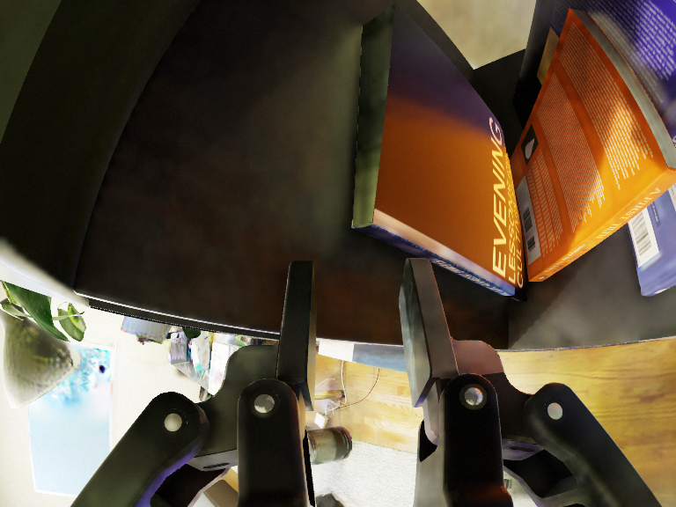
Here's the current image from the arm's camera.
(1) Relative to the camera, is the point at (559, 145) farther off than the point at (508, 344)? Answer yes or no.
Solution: no
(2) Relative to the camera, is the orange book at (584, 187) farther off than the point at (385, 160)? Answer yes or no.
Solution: yes
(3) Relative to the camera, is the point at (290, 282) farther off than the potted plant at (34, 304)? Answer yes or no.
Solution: no
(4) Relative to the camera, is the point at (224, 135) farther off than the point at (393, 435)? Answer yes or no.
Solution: no
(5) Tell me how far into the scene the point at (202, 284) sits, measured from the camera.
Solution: 93 millimeters
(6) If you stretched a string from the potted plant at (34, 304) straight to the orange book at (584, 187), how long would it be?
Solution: 421 millimeters
